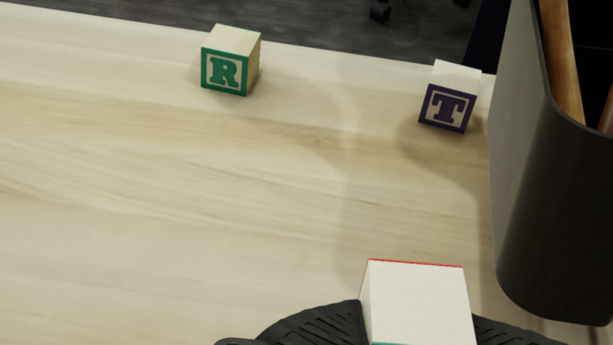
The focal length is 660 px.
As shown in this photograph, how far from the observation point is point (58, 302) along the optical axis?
0.29m

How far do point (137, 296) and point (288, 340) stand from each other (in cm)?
14.7

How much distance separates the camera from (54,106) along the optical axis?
384 mm

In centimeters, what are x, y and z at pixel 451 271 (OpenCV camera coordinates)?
(4.4, 3.0, 20.0)

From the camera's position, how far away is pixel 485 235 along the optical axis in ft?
1.14

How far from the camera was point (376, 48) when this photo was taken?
2081 millimetres

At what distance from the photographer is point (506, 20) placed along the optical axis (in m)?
1.49

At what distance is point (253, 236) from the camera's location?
0.33m

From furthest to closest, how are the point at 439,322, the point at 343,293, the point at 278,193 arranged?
the point at 278,193
the point at 343,293
the point at 439,322

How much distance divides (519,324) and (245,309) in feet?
0.41

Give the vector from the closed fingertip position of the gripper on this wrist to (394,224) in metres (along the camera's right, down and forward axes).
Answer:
(0.014, -0.012, 0.143)

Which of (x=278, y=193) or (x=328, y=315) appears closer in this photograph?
(x=328, y=315)

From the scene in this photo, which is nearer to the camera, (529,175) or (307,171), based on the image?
(529,175)

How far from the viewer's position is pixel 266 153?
37.4cm

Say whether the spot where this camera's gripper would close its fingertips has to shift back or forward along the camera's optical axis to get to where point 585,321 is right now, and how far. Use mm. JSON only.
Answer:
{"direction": "forward", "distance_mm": 60}

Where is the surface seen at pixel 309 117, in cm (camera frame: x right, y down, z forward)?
(0.2, -3.3, 40.3)

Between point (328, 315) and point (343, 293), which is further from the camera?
point (343, 293)

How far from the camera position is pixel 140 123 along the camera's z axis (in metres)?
0.38

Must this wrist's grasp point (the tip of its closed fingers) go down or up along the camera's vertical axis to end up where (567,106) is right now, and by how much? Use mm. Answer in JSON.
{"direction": "up", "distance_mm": 64}

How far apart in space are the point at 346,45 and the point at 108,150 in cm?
177.4

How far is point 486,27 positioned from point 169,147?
1282 millimetres

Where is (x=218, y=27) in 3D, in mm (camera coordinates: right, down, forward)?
(-54, -90, 410)

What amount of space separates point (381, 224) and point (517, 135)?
0.10m

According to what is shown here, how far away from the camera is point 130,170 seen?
0.35 m

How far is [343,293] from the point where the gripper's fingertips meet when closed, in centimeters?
11.0

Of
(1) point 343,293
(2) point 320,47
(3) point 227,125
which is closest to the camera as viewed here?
(1) point 343,293

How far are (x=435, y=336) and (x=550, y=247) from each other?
81 millimetres
